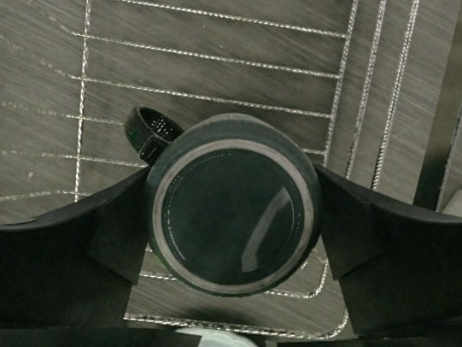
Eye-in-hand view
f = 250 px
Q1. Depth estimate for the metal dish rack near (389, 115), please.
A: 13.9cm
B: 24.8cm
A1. A

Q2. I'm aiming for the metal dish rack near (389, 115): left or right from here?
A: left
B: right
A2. B

